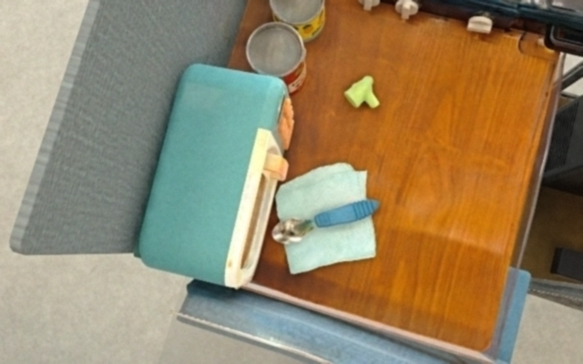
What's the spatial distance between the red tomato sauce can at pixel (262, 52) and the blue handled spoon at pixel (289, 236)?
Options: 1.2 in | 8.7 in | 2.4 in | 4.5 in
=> 8.7 in
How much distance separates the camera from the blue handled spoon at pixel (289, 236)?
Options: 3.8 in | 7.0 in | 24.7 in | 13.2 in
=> 24.7 in
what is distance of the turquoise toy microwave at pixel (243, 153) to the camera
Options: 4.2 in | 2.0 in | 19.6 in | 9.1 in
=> 19.6 in
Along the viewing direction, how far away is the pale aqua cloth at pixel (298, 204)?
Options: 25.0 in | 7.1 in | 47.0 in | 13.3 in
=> 25.0 in
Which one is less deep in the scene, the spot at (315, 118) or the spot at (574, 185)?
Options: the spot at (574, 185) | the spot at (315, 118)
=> the spot at (315, 118)
